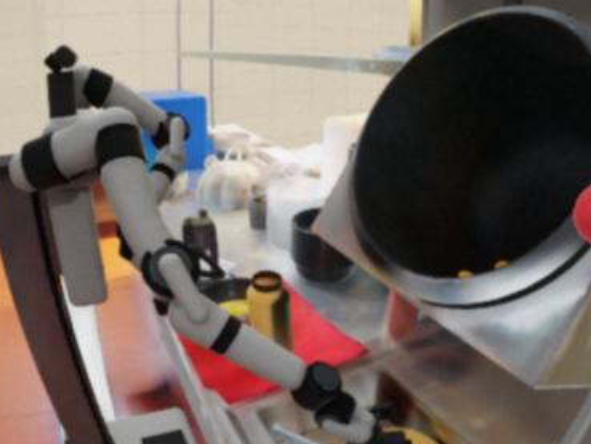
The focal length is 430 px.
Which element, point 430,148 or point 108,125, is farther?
point 430,148

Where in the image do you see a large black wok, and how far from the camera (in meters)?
[506,113], 0.687 meters

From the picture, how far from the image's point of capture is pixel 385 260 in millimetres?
500

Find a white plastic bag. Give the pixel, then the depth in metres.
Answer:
(229, 191), 1.561 metres

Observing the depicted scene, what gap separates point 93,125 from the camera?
633 millimetres

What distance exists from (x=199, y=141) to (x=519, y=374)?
76.94 inches

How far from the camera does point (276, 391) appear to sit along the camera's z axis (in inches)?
31.07

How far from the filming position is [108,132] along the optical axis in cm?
62.8

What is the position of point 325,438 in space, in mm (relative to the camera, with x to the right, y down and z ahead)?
(63, 458, 820)

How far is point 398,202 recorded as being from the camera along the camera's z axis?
678 millimetres

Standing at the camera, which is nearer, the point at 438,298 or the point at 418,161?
the point at 438,298

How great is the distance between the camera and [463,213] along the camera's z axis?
0.77 m

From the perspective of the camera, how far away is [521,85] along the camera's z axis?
0.62 m

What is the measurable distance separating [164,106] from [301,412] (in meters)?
1.61

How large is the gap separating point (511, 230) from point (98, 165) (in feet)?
2.42

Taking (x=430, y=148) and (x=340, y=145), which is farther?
(x=340, y=145)

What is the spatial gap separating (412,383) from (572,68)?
25.49 inches

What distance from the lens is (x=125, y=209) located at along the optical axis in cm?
61.0

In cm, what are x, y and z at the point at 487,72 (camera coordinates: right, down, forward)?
(31.7, -23.6, 61.5)
